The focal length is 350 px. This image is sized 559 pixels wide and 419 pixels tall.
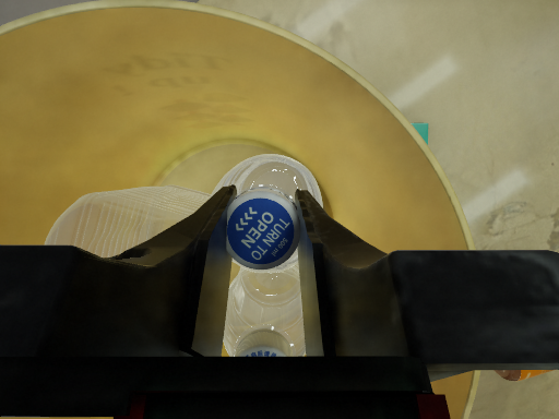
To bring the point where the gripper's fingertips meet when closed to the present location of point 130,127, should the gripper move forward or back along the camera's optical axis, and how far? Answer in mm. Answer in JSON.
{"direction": "forward", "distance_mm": 83}

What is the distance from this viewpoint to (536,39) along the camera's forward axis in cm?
34.7

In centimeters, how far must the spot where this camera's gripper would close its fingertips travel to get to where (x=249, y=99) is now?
8.1

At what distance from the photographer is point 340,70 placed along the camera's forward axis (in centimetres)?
11.2

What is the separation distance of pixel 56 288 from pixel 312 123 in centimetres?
17.5

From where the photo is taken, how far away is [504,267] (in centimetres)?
4.0

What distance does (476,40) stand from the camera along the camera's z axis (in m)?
0.35

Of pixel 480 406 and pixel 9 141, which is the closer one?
pixel 9 141

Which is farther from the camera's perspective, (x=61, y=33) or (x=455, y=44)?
(x=455, y=44)

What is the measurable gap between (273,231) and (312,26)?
29.2cm

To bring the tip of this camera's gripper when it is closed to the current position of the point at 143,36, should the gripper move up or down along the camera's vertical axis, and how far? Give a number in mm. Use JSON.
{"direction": "up", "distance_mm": 54}

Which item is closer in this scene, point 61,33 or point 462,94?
point 61,33

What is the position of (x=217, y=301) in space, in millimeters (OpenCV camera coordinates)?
(-20, 30, 115)

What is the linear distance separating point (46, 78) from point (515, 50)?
40.1cm

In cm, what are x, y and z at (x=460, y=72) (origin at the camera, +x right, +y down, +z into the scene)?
(18.0, -13.7, 35.0)

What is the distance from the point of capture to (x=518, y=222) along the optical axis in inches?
14.31

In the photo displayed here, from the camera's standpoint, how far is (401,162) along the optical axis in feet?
0.45

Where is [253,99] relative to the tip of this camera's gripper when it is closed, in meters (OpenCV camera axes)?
(-0.008, -0.054, 0.056)

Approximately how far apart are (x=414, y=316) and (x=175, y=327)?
58 mm

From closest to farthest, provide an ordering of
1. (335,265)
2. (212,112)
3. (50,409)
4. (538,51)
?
(50,409) < (335,265) < (212,112) < (538,51)

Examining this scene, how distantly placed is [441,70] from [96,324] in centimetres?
38.9

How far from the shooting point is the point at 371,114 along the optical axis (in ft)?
0.41

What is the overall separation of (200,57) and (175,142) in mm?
170

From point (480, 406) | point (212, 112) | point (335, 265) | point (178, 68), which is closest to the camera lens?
point (335, 265)

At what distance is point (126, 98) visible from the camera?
19.0 centimetres

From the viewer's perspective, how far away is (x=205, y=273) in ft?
0.31

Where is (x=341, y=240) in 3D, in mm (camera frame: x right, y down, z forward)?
(17, 8, 95)
